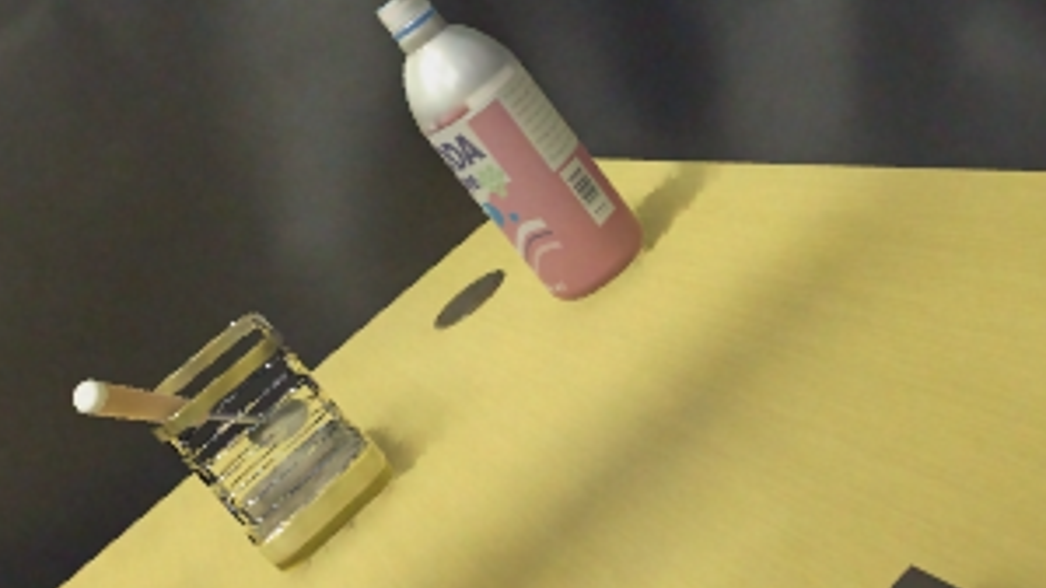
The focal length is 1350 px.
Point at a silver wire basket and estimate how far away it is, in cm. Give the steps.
Position in the image: (344, 488)
Opposite edges: (213, 490), (325, 392)
Size in pixels = √((325 − 213)² + (490 − 392)²) = 149 px
Physical size ≈ 7.8 cm
Distance from the camera = focal length × physical size ÷ size in pixels = 1350 × 7.8 ÷ 149 = 70.7 cm
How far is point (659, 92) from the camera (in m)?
1.116
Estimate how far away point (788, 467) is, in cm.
46.7
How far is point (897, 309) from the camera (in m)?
0.513
